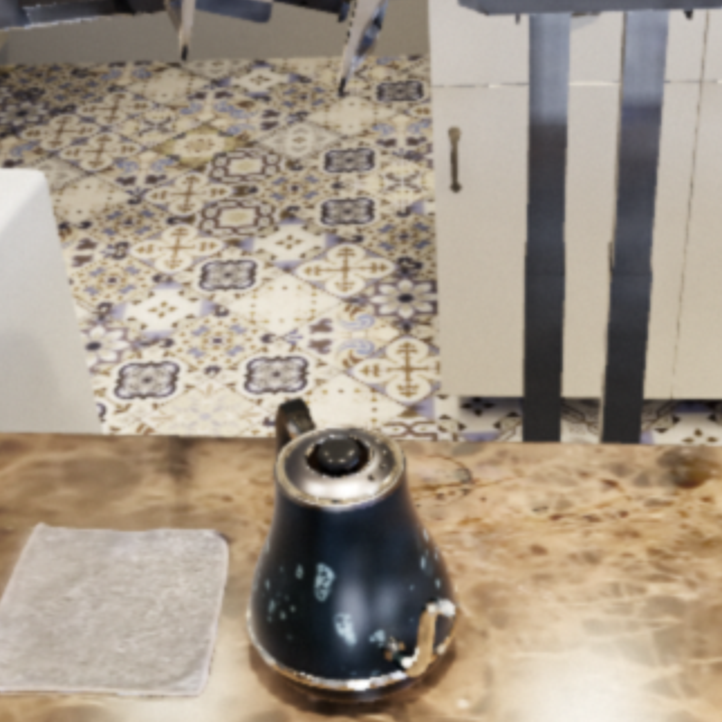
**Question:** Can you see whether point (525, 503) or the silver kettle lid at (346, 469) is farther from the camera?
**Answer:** Point (525, 503) sits farther back.

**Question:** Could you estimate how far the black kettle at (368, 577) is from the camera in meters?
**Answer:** The depth is 0.954 metres.

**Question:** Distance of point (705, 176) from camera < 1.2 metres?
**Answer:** no

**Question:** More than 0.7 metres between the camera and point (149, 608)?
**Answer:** yes

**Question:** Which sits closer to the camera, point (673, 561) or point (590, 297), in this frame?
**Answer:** Looks like point (673, 561).

